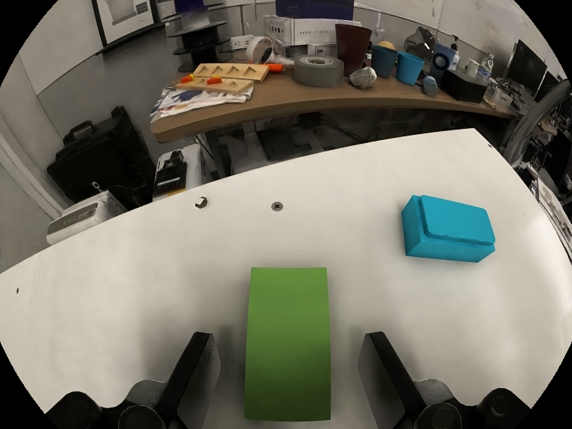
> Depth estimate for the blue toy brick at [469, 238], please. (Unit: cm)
9.1 cm from the camera.
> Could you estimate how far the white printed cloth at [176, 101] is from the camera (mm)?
Close to 389 mm.
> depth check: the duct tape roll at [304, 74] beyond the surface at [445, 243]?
Yes.
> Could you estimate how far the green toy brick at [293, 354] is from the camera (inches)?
The camera is 2.7 in from the green toy brick at [293, 354].
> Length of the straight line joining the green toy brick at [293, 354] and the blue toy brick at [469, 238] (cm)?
Estimated: 11.1 cm.
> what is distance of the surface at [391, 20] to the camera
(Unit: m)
0.675 m.
